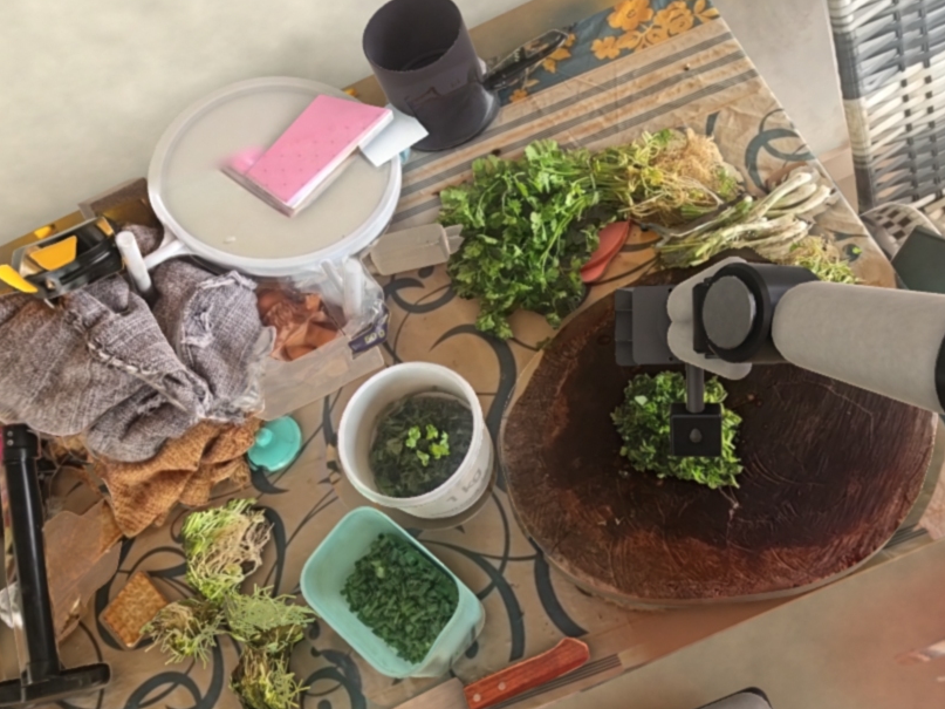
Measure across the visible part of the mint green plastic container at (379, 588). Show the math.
Real span ≈ 17.6 cm
Opposite edges: (325, 538), (456, 660)
Span in the image = √((456 − 325)² + (660 − 538)²) = 179 px
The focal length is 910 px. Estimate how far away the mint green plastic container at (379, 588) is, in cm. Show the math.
Distance = focal length × real span / span in the image = 910 × 17.6 / 179 = 89.5 cm
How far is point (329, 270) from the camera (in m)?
1.049
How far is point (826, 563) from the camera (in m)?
0.825
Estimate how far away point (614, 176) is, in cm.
105.2
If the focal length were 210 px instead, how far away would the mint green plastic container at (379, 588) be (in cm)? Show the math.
Distance = focal length × real span / span in the image = 210 × 17.6 / 179 = 20.6 cm
